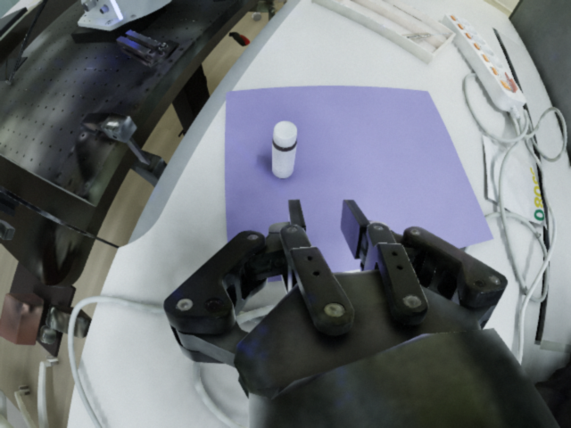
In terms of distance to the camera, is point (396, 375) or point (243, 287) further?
point (243, 287)

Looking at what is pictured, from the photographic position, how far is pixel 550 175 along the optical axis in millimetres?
338

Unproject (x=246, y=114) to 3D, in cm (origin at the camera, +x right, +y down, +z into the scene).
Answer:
(-5.1, -13.0, 32.9)

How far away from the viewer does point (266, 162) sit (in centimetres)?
30.6

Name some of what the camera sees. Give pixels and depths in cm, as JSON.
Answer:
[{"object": "small bottle", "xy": [281, 145], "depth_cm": 23.7}, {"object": "power strip cord", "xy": [515, 260], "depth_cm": 26.9}, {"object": "white power strip", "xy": [472, 45], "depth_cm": 38.8}, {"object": "white cables", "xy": [544, 264], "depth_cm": 24.3}]

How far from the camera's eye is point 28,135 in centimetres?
27.8

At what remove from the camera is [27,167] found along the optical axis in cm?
25.9

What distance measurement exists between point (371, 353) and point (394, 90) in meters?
0.40

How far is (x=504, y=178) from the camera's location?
1.047ft

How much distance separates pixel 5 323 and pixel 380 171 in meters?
0.50

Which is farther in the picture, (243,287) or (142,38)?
(142,38)

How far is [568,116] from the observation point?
1.199 ft

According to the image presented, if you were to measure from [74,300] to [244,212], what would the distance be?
3.722 ft

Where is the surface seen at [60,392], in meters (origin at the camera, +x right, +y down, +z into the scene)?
(-1.044, 0.829, 0.719)

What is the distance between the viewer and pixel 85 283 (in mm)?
909

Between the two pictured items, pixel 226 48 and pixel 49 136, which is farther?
pixel 226 48

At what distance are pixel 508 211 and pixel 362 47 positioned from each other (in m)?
0.37

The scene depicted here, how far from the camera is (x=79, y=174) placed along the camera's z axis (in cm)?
25.9
